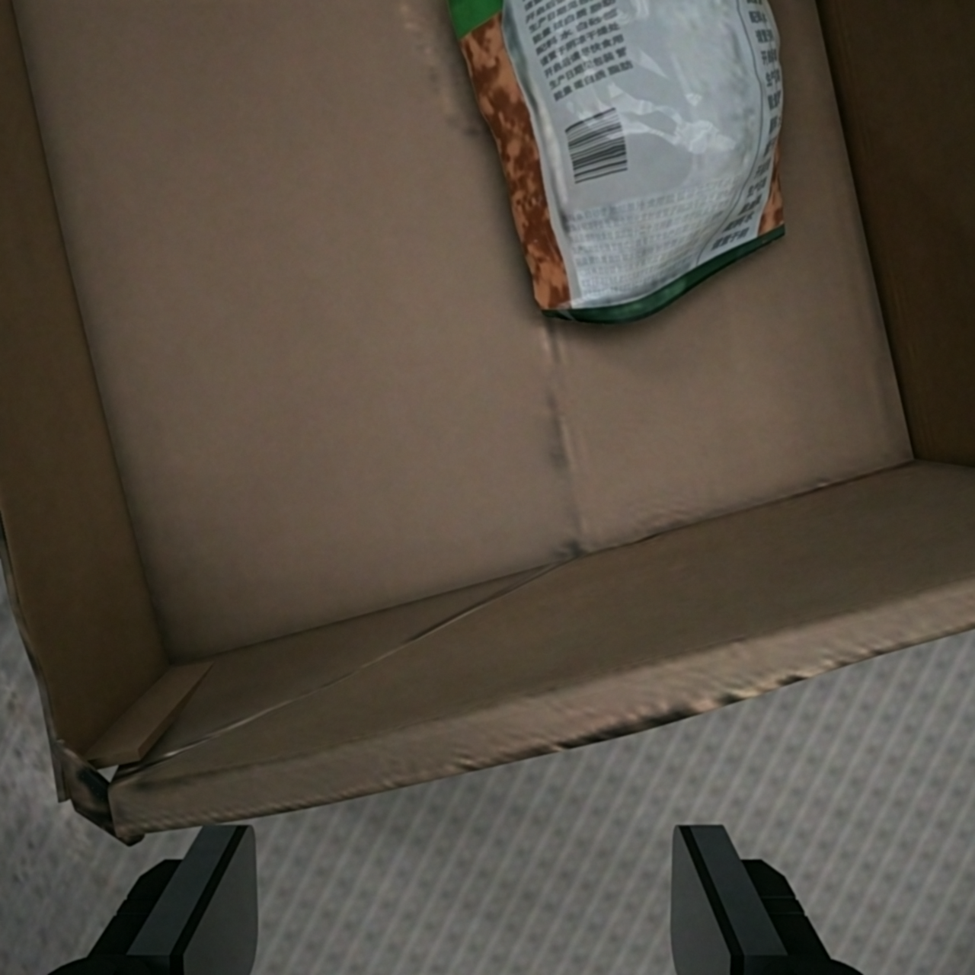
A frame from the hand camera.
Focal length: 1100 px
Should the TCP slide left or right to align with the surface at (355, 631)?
left

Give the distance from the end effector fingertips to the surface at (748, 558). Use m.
around 0.149 metres

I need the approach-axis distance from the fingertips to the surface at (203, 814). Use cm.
around 6.3 centimetres

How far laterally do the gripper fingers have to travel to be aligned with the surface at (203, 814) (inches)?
left: 2.2 inches

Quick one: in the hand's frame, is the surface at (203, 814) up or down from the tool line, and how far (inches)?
down: 0.7 inches

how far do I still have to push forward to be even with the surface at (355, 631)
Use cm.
around 15.5 centimetres

